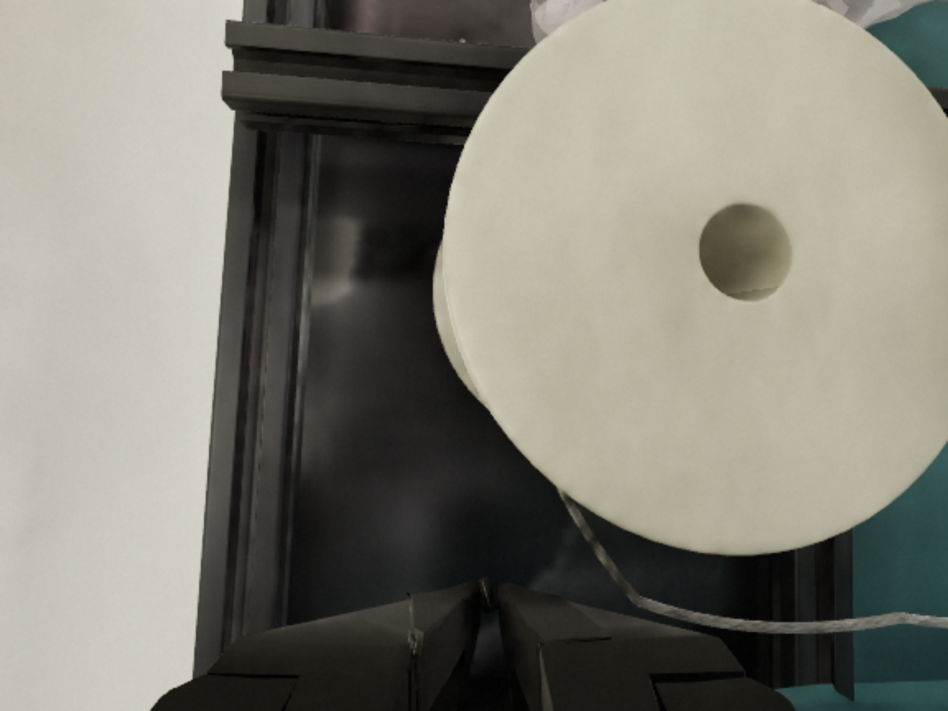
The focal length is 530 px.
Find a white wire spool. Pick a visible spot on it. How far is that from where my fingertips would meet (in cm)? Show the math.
Where the fingertips would meet: pixel (489, 597), depth ~ 13.4 cm
White wire spool: pixel (680, 341), depth ~ 8.8 cm
Ahead = object depth - fingertip depth = 8.8 - 13.4 = -4.6 cm
Right of the fingertips ~ 3.2 cm
Down from the fingertips ~ -6.9 cm
Distance = sqrt(ahead**2 + right**2 + down**2) = sqrt((-4.6)**2 + 3.2**2 + (-6.9)**2) = 8.9 cm
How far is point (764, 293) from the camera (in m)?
0.094
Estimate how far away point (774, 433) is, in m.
0.089
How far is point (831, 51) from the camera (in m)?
0.097
